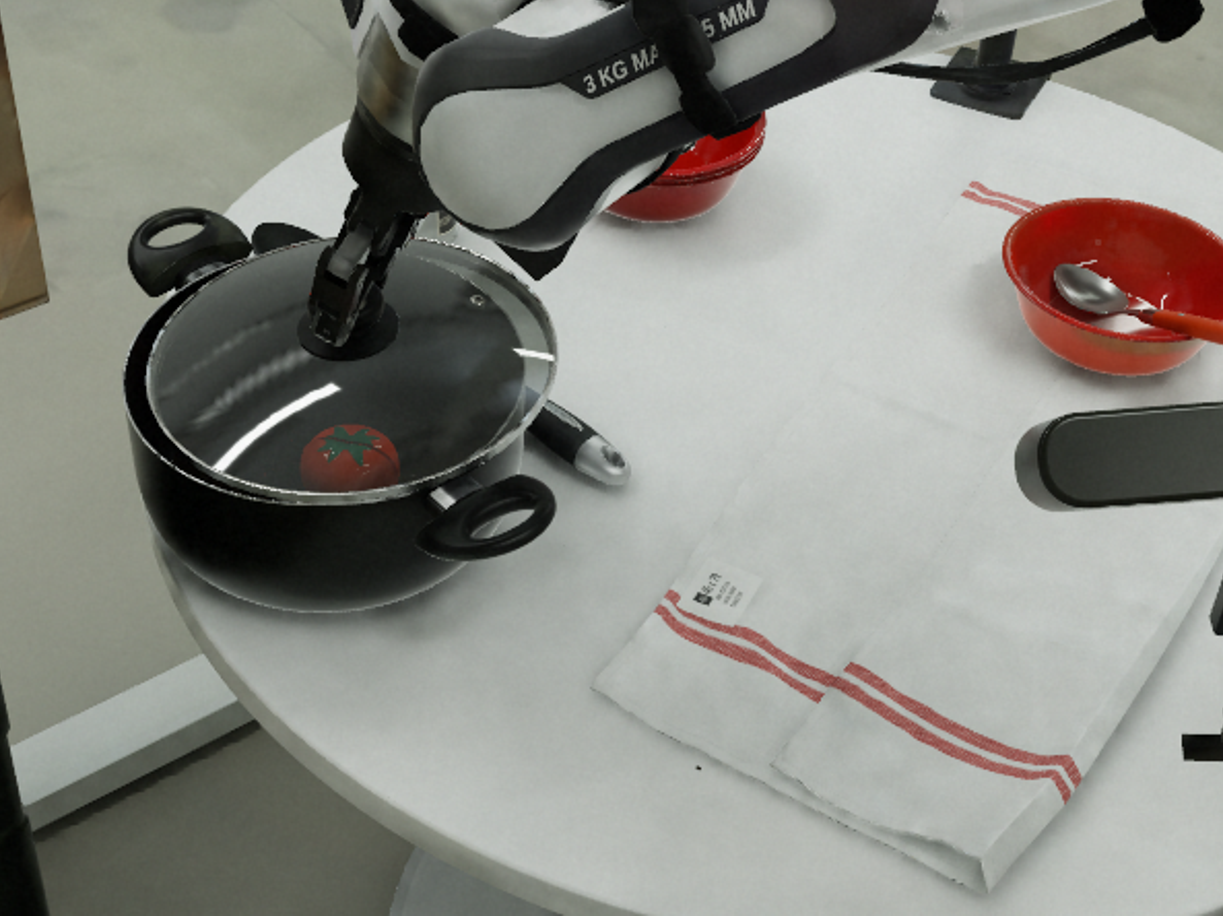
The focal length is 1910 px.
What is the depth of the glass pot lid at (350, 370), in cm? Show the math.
Physical span: about 24.5 cm
Opposite edges: (146, 370), (556, 370)
Span in pixels = 556 - 146 = 410 px
Distance from the camera = focal length * physical span / span in pixels = 1910 * 24.5 / 410 = 114.1 cm
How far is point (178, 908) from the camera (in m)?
1.825
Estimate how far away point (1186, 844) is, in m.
1.004
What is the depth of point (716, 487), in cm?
122.0
